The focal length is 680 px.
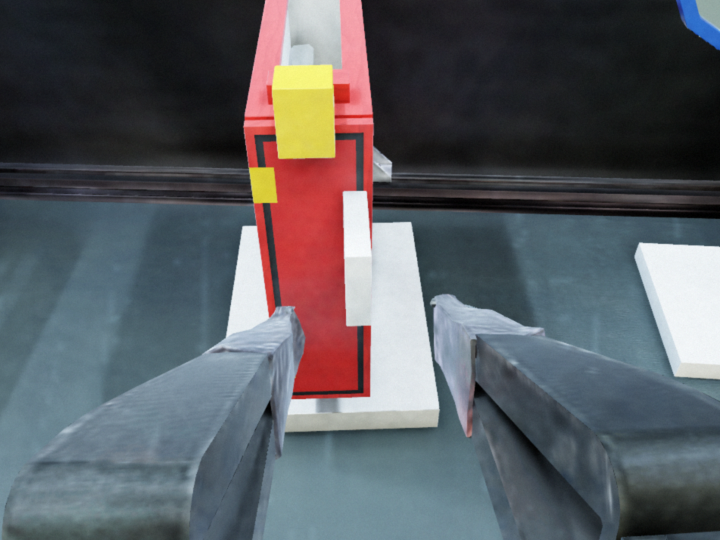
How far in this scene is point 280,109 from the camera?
0.18 m

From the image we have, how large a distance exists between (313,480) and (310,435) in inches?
1.01

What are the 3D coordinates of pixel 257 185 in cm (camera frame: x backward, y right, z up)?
(-22.3, -3.4, 2.8)

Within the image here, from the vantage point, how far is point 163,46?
1.424ft

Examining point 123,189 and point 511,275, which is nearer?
point 511,275

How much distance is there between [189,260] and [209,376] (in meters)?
0.34

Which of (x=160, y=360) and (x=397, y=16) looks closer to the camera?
(x=160, y=360)

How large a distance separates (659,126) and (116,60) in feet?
1.19

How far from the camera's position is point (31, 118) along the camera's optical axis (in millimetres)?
474

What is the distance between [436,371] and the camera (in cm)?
36.9

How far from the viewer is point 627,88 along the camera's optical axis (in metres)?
0.44

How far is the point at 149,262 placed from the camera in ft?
1.43

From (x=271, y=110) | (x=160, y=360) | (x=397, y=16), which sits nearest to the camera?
(x=271, y=110)

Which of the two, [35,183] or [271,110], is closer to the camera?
[271,110]

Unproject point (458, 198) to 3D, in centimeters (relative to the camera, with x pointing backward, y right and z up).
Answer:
(-47.6, 6.9, 5.1)

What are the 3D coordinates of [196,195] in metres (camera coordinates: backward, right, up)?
(-0.484, -0.117, 0.054)

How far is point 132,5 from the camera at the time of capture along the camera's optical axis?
417mm

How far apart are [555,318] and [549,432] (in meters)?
0.32

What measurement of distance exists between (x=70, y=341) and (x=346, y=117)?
0.25m

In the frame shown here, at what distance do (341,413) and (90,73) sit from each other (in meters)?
0.29

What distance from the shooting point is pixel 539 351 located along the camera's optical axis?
111mm

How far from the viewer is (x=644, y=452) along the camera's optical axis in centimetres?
7.5

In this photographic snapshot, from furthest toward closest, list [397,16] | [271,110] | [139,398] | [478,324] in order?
[397,16] > [271,110] > [478,324] > [139,398]
